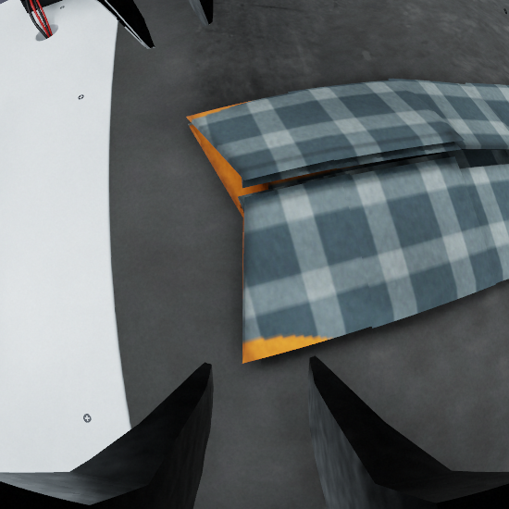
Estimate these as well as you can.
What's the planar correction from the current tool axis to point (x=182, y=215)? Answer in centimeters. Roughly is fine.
Go 4 centimeters left and 3 centimeters up.

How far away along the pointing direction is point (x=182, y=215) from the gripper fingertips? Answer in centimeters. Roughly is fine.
11 centimeters ahead.

